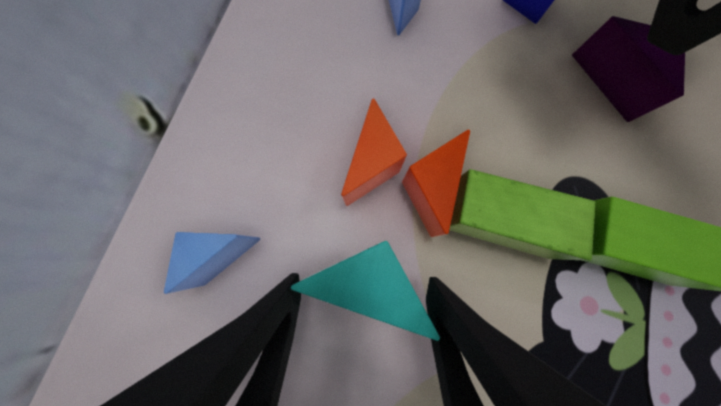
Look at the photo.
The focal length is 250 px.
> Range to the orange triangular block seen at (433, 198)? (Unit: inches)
4.6 inches
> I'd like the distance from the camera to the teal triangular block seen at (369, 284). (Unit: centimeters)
9.0 centimeters
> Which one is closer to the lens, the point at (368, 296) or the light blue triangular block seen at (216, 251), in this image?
the point at (368, 296)
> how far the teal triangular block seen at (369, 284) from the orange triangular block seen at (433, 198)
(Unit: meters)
0.052 meters
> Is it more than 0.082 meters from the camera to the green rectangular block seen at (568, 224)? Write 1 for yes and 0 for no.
1
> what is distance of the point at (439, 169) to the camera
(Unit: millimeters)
120 millimeters
